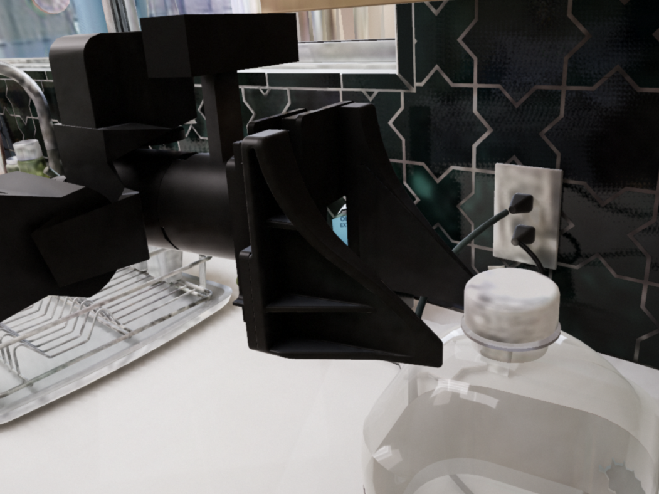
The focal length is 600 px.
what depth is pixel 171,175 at 31 centimetres.
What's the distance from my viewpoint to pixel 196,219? 30 centimetres.
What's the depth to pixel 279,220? 25 centimetres.
